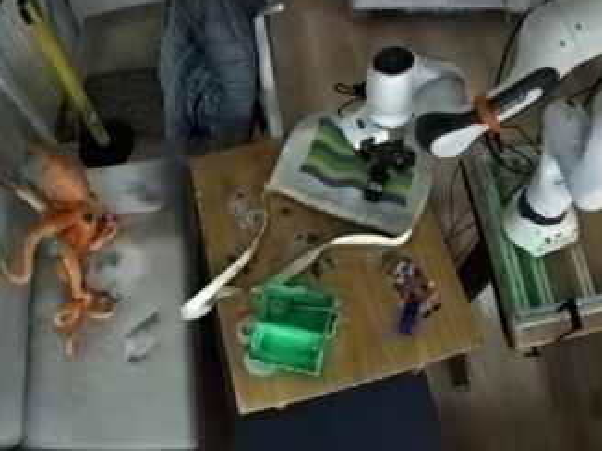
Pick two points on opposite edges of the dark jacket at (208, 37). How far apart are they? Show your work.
Real size ≈ 21.7 cm
Opposite edges: (160, 35), (256, 40)
Apparent size = sqrt((256 - 160)^2 + (40 - 35)^2) = 96 px
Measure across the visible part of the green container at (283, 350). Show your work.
Real size ≈ 15.9 cm
Opposite edges: (282, 367), (300, 286)
Apparent size = sqrt((300 - 282)^2 + (367 - 286)^2) = 83 px
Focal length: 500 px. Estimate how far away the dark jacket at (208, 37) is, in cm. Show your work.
Depth = focal length * real size / apparent size = 500 * 21.7 / 96 = 113.0 cm
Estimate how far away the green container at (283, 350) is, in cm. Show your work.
Depth = focal length * real size / apparent size = 500 * 15.9 / 83 = 95.8 cm
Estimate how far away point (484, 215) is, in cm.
126.9
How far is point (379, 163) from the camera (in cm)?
108.0
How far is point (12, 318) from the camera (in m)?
1.452
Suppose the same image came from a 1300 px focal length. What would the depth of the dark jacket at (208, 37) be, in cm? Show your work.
Depth = focal length * real size / apparent size = 1300 * 21.7 / 96 = 293.9 cm
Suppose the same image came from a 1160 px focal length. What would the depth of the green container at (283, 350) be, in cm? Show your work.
Depth = focal length * real size / apparent size = 1160 * 15.9 / 83 = 222.2 cm
